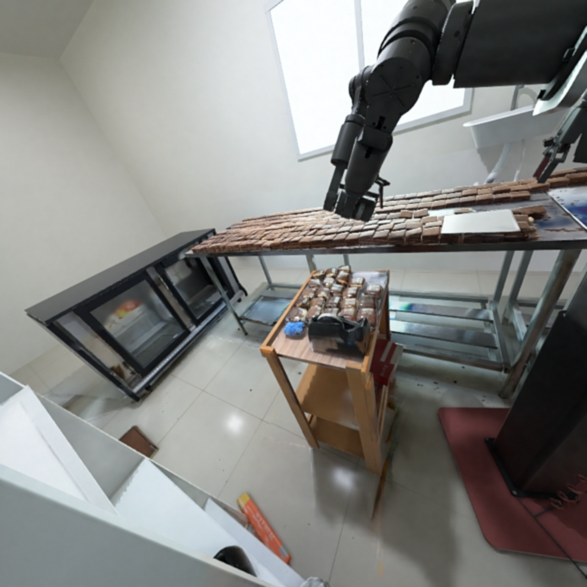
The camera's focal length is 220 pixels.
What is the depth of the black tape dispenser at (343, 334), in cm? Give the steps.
True size ≈ 18.4 cm
Endpoints: (308, 328), (369, 339)
Size in the image = √((369 − 308)² + (339 − 328)²) = 62 px
Distance = focal length × true size ÷ size in the image = 220 × 18.4 ÷ 62 = 65.3 cm
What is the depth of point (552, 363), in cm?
57.9
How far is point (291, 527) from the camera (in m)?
0.910
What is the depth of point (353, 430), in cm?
102.8
